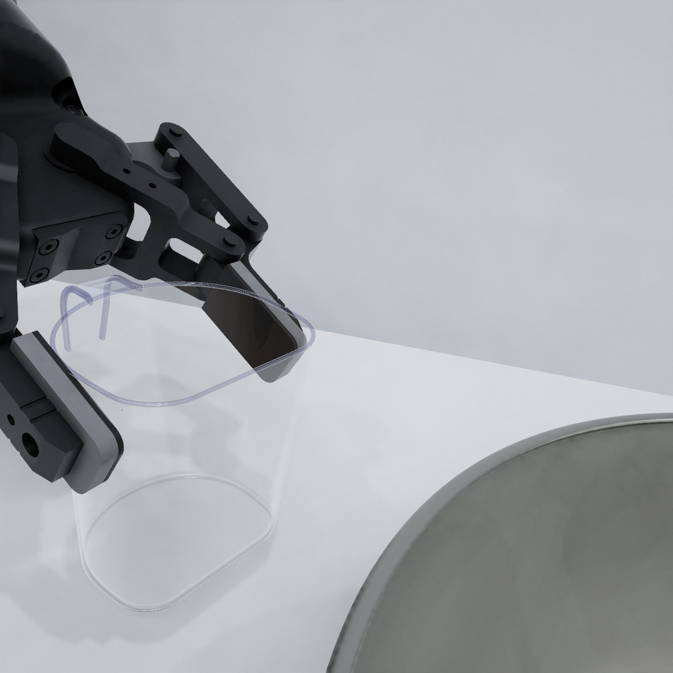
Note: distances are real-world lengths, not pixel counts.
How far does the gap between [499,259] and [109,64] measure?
0.771ft

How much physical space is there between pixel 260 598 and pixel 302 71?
0.25 meters

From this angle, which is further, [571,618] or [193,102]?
[193,102]

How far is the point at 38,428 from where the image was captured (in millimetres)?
155

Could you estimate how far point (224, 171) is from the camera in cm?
37.3

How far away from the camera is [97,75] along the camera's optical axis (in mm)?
364

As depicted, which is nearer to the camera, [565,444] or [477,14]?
[565,444]

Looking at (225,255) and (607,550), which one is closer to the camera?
(607,550)

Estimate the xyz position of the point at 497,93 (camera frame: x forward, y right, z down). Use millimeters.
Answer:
(325, 78, -118)

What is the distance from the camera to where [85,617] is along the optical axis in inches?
8.26

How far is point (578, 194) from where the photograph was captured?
1.109ft

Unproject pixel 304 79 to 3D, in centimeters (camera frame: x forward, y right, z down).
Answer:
(34.2, -1.6, -13.1)

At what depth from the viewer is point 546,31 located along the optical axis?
0.31 meters

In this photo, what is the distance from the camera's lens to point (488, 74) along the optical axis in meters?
0.32

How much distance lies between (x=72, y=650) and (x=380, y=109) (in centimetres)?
27.1

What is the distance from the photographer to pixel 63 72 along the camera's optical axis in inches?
8.69

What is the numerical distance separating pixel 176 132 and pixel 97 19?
150mm
